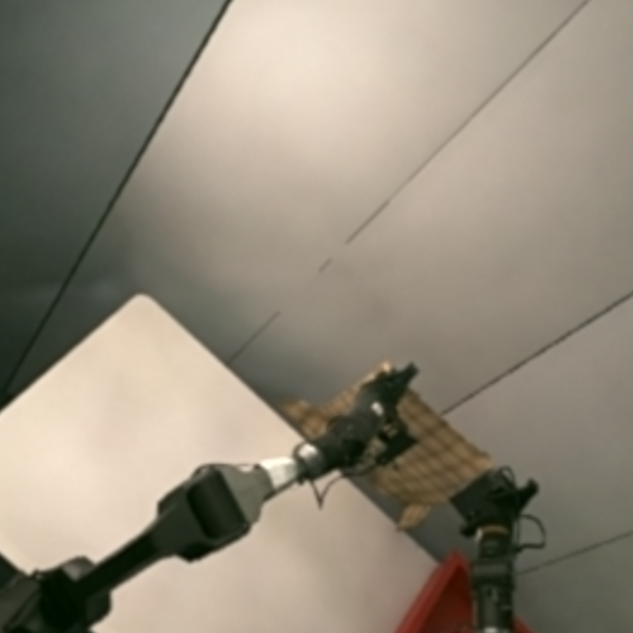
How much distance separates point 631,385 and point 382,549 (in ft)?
2.03

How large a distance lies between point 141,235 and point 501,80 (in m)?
0.78

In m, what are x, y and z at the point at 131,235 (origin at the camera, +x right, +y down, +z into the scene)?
(-0.378, -0.160, 1.649)

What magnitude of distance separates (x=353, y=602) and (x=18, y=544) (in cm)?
66.6

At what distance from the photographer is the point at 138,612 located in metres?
1.32

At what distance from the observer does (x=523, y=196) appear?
4.388ft

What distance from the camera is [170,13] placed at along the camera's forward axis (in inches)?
49.90

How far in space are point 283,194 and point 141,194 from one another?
289mm

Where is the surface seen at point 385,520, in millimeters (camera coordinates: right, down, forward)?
(152, 453, 1717)

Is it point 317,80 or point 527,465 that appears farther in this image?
point 527,465

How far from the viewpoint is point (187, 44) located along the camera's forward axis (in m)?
1.31

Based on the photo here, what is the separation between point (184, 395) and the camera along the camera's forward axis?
1.60 metres

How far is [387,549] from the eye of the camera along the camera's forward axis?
1.68 metres

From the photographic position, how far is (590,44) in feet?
3.81

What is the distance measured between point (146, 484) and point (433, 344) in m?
0.62

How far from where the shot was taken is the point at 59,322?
6.272 feet

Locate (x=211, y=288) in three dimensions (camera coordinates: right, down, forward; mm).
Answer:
(-224, -54, 1709)

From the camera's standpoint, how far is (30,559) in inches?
50.16

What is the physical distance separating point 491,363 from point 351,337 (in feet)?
0.97
